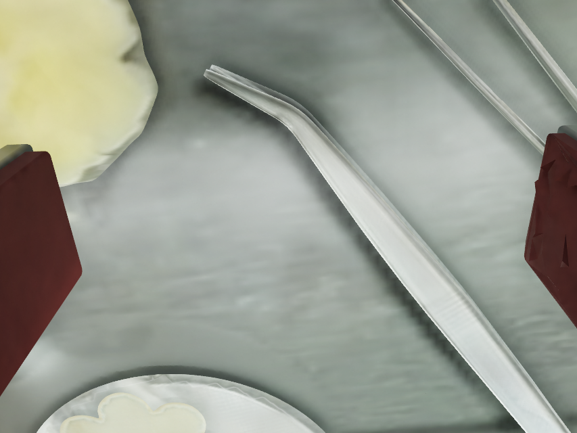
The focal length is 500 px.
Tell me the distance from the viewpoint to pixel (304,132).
Approx. 9.8 cm
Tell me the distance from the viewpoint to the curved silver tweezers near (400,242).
Approx. 10.8 cm
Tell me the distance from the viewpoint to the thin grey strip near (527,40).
Approx. 9.2 cm
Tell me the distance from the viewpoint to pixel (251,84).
Approx. 10.1 cm
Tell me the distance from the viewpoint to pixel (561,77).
Approx. 9.3 cm
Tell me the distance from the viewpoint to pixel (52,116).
Approx. 9.2 cm
